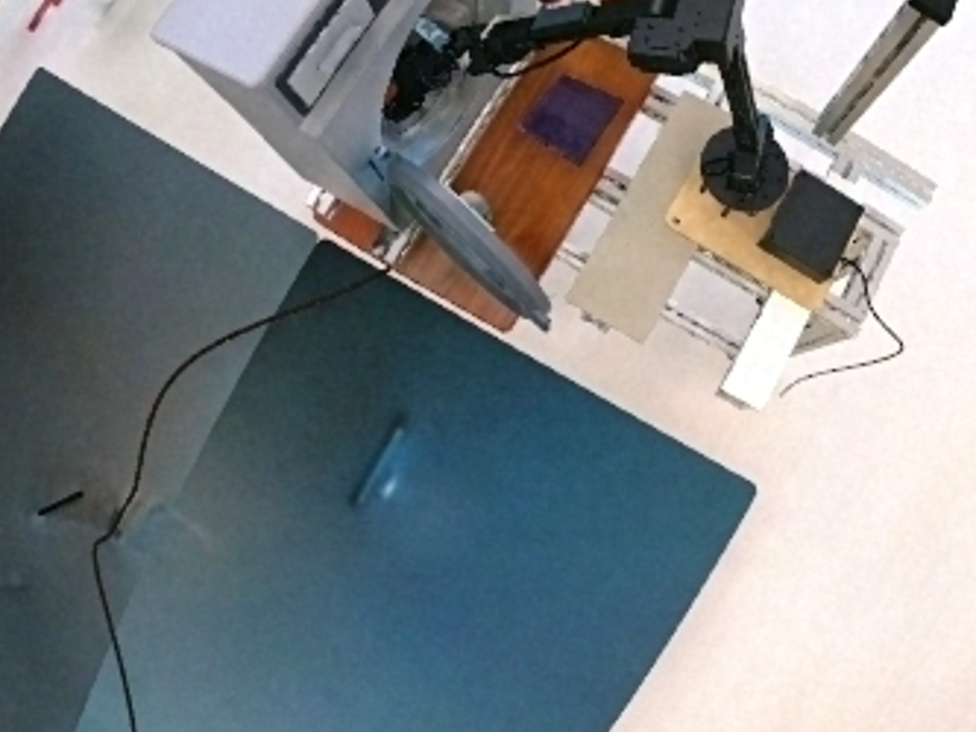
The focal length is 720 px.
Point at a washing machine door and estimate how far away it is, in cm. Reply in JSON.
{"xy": [488, 253], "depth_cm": 63.1}
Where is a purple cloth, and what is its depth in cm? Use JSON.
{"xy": [555, 118], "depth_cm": 96.2}
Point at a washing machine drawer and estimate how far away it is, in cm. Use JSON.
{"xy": [309, 86], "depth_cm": 54.9}
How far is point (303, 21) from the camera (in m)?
0.498
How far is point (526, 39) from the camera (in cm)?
60.9
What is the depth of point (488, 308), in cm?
93.9
